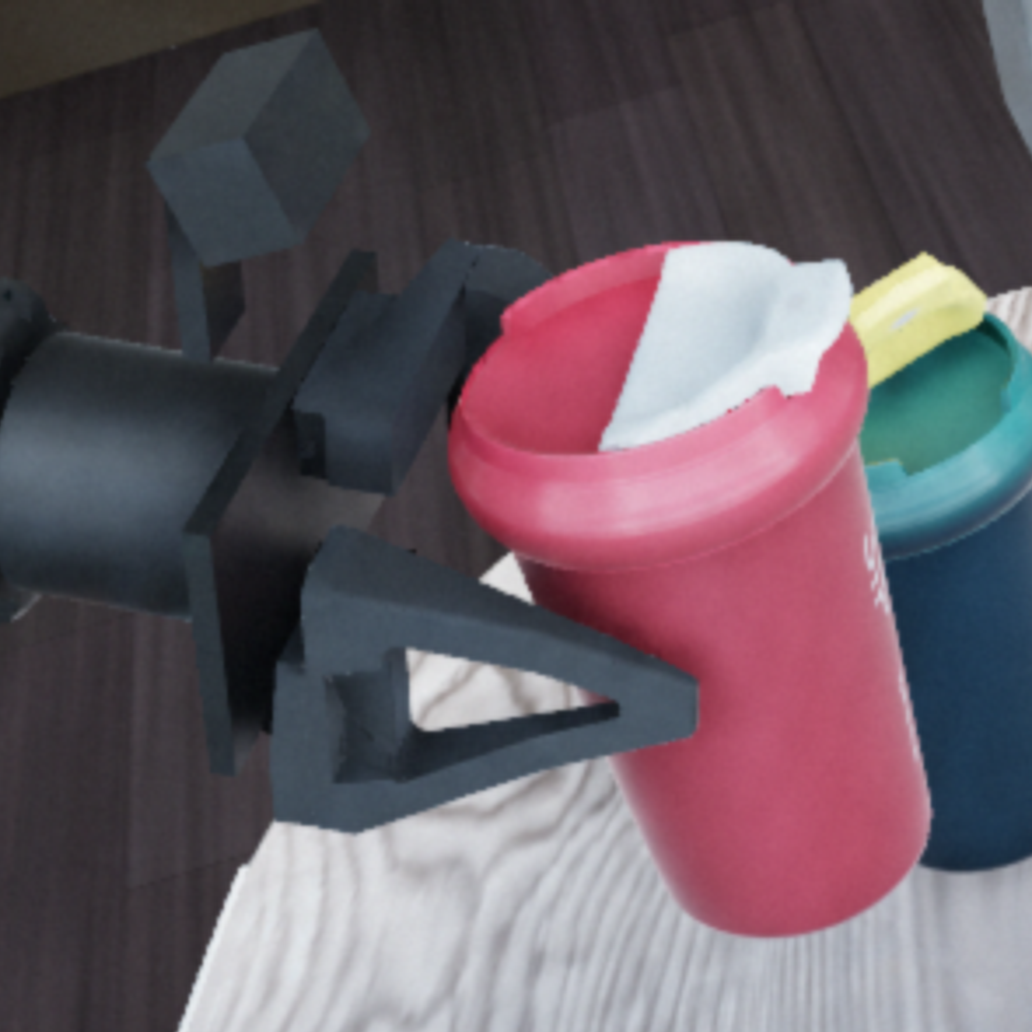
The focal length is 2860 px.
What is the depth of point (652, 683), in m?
0.56
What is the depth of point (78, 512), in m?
0.59
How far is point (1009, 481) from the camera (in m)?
0.68
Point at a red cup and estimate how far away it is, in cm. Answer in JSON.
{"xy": [666, 435], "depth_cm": 54.1}
